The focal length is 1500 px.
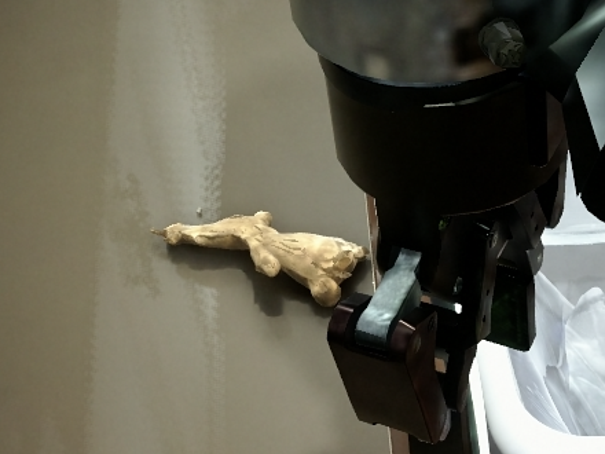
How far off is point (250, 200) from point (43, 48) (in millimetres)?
198

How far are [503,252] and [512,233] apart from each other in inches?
0.80

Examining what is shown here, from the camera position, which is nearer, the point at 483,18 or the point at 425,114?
the point at 483,18

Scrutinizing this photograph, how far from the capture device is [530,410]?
113.4cm

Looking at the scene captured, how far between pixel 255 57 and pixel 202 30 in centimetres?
4.4

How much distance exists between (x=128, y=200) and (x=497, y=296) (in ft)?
0.947

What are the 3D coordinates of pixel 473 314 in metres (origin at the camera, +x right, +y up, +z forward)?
(0.054, -0.028, 0.476)

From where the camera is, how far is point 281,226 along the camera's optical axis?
754 millimetres

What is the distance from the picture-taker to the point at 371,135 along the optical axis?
43.0cm

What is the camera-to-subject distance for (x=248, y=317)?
2.337 ft

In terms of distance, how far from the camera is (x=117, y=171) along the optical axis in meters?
0.802

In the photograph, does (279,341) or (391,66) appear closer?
(391,66)

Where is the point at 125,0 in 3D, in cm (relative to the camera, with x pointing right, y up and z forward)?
(-10.8, 13.8, 91.6)

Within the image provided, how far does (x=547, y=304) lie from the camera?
1.317 m

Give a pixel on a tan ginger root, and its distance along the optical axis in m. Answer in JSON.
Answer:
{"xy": [300, 253], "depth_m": 0.708}

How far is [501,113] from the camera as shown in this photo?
41.6cm

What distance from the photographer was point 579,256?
138.7 cm

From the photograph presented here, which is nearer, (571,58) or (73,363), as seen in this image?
(571,58)
